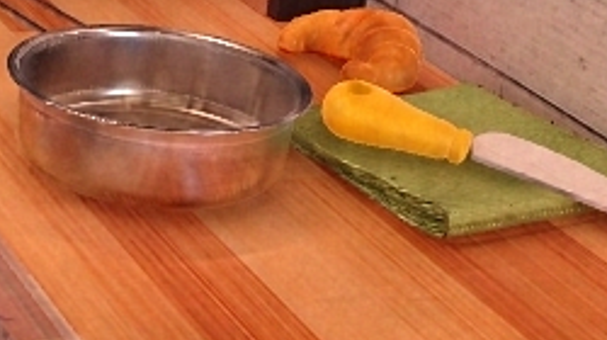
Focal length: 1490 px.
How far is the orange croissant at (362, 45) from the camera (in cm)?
63.9
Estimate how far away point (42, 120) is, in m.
0.461
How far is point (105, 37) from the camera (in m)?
0.524
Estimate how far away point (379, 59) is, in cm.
59.8
